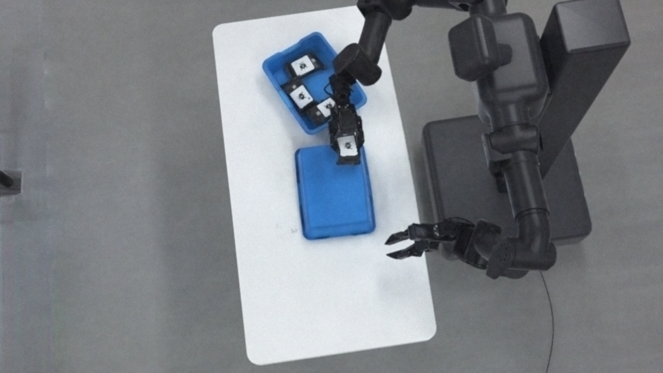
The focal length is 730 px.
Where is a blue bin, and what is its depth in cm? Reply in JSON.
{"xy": [343, 201], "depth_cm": 231.2}
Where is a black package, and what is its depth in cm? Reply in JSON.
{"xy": [304, 100], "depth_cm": 246.3}
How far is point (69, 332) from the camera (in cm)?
303.3
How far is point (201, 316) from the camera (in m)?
3.043
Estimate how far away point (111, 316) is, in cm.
304.9
